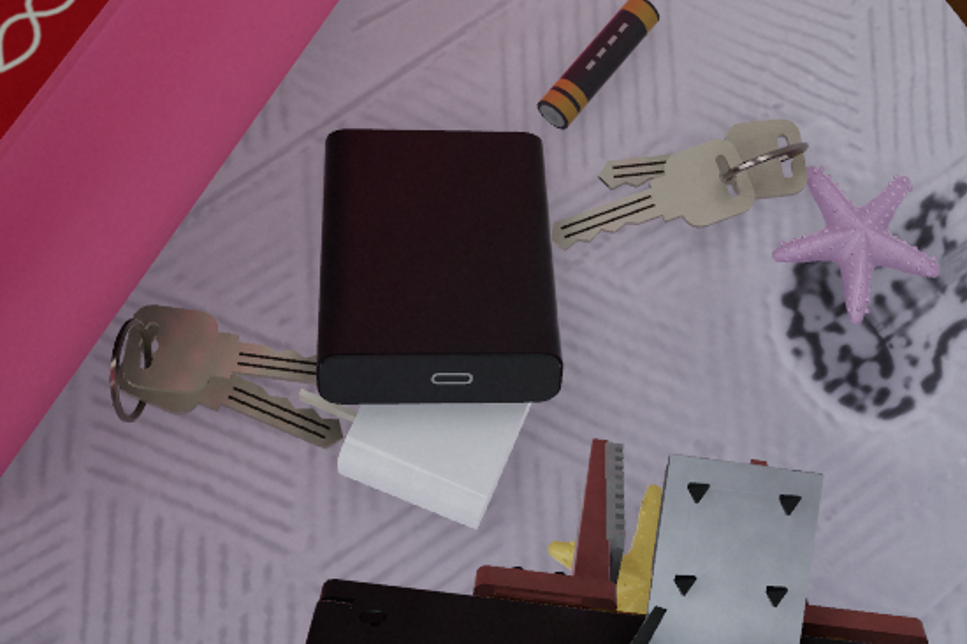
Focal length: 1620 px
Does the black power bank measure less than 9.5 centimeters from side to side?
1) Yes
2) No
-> 1)
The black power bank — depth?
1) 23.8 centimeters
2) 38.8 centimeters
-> 2)
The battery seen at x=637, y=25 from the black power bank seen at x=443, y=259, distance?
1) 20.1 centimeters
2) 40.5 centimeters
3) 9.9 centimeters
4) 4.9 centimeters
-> 3)
